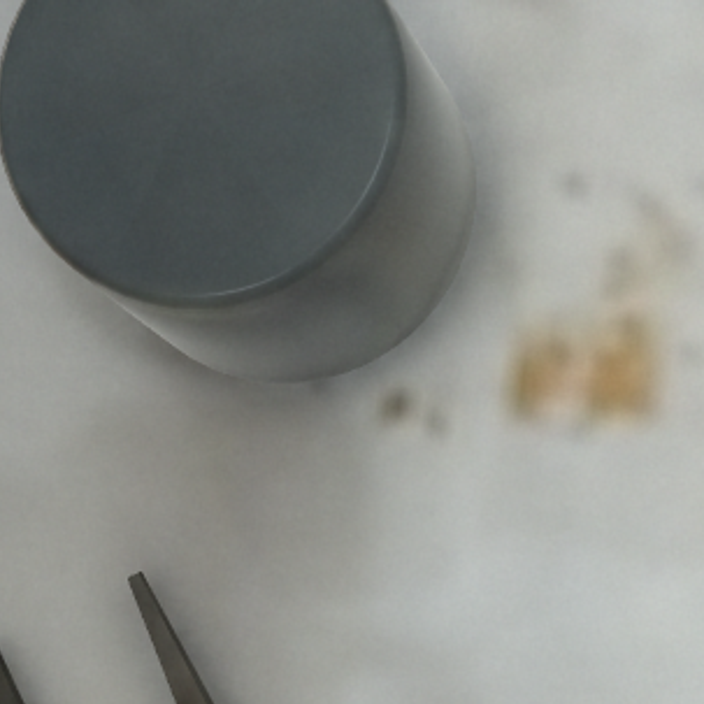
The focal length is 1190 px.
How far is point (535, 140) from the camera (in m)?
0.184
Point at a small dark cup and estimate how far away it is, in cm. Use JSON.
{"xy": [303, 147], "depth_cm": 14.1}
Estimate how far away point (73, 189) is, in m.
0.144
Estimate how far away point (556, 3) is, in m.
0.184
